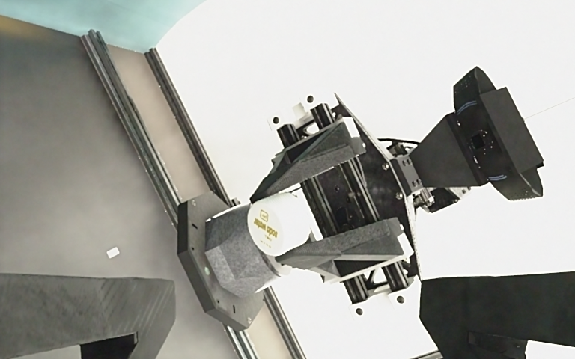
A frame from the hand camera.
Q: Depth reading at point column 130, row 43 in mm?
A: 734
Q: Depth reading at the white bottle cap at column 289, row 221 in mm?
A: 220
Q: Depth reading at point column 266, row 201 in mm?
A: 224
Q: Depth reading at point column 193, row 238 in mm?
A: 597
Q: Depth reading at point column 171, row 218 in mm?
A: 638
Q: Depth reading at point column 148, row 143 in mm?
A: 634
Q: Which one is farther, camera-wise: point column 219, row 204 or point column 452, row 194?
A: point column 219, row 204
